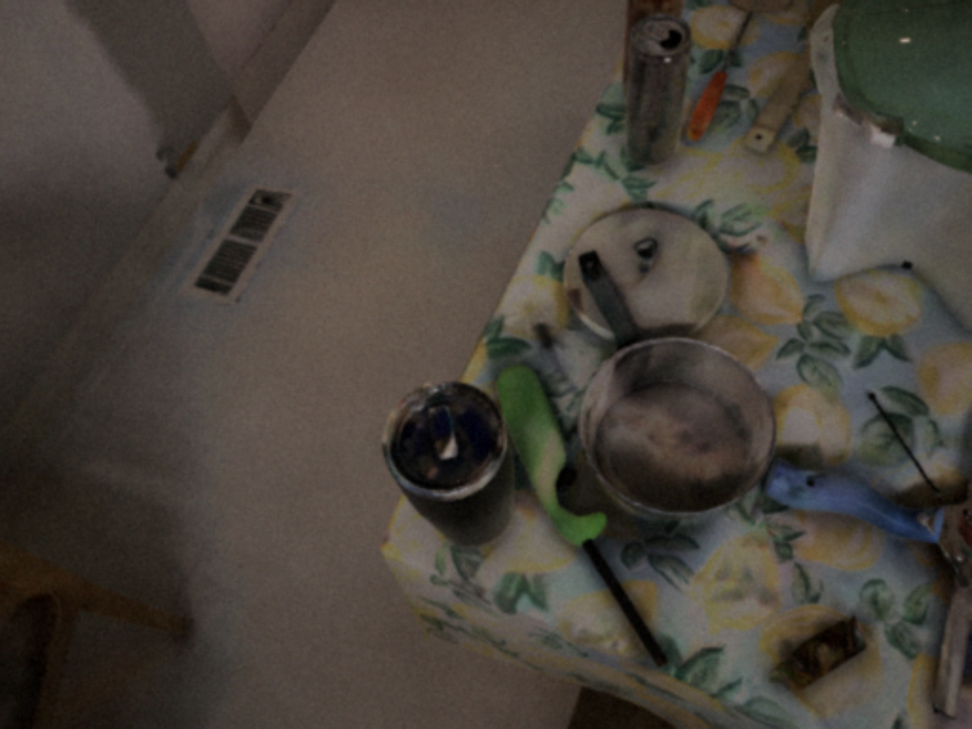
The real width of the black tumbler at <443, 428> is roughly 8.2 cm.
In this photo, of the tall silver can at <667, 67> and the black tumbler at <443, 428>, the one closer to the camera is the black tumbler.
The depth of the saucepan at <642, 428> is 73.6 cm.
Physically, the tall silver can at <667, 67> is about 15.4 cm in length.
